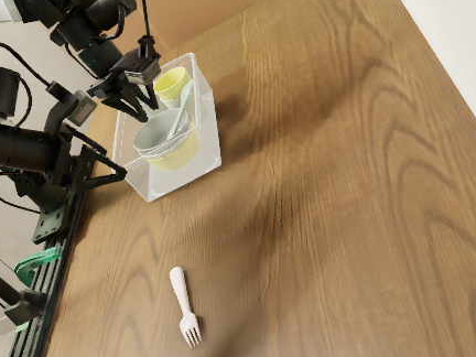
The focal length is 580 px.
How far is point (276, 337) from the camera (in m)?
0.720
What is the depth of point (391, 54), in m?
1.033
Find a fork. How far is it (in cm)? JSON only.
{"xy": [185, 322], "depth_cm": 79.5}
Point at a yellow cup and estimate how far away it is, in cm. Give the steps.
Location: (173, 83)
Opposite edges: (156, 94), (188, 73)
Size in the image = √((188 - 156)² + (94 - 73)²) = 38 px
Physical size ≈ 7.3 cm
Distance from the camera = focal length · physical size / size in the image = 580 · 7.3 / 38 = 111.4 cm
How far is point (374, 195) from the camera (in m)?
0.809
